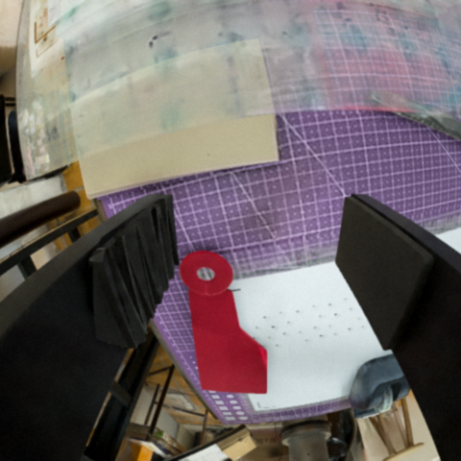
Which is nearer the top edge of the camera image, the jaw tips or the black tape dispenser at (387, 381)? the jaw tips
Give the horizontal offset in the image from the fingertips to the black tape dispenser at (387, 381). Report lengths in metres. right: 0.141 metres
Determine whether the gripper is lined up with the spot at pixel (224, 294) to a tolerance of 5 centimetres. no
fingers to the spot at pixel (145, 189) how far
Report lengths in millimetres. 101 millimetres
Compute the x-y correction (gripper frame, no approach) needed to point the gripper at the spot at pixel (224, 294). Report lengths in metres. left: 0.021 metres, then down: 0.076 metres
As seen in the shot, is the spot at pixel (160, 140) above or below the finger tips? above
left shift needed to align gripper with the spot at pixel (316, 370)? no
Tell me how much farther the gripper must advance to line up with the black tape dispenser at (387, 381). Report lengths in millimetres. 26 millimetres
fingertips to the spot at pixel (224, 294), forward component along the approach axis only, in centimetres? 6.0 centimetres
